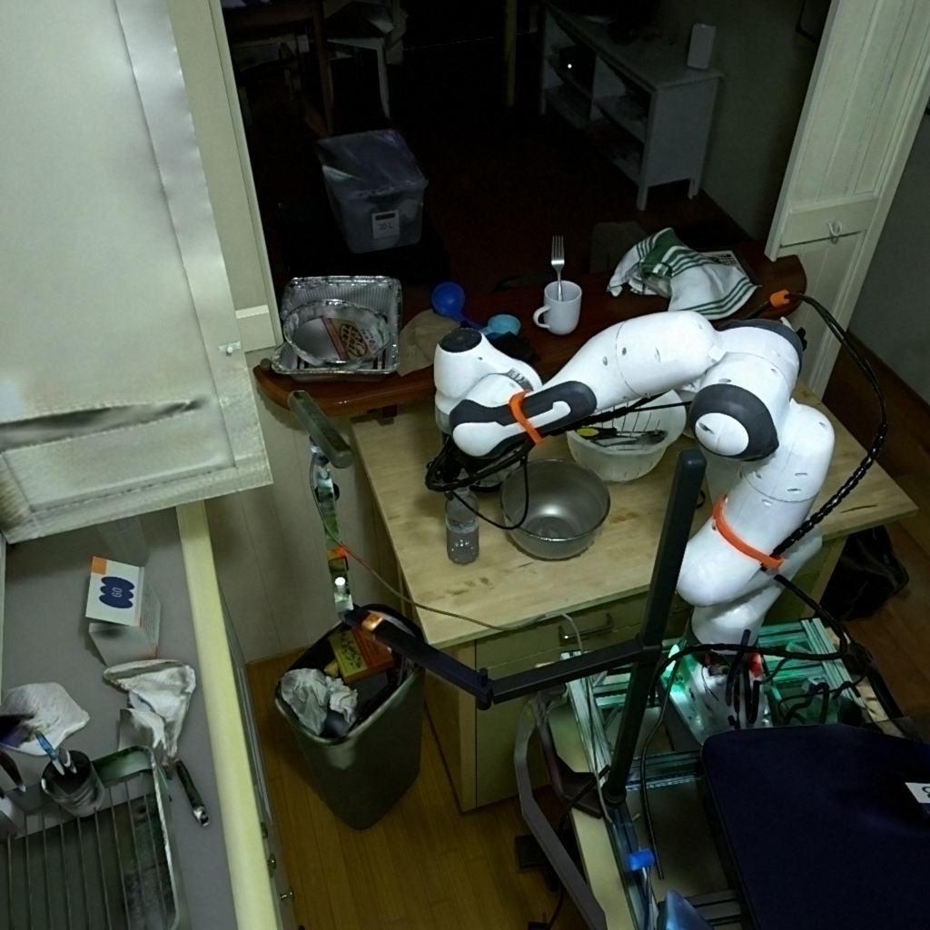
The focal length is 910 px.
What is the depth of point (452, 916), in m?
2.20
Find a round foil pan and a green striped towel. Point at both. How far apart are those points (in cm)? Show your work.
Round foil pan: pixel (361, 339), depth ≈ 203.0 cm
Green striped towel: pixel (706, 297), depth ≈ 203.6 cm
Offset in the image plane ≈ 77.4 cm
Depth offset = 203.6 - 203.0 = 0.6 cm
Distance = √(offset in the image plane² + depth offset²) = √(77.4² + 0.6²) = 77.4 cm
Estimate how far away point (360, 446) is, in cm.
203.6
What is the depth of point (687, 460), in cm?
93.4
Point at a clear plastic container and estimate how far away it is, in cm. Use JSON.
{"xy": [375, 203], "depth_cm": 331.1}
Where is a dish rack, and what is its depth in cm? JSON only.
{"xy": [64, 780], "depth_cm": 139.5}
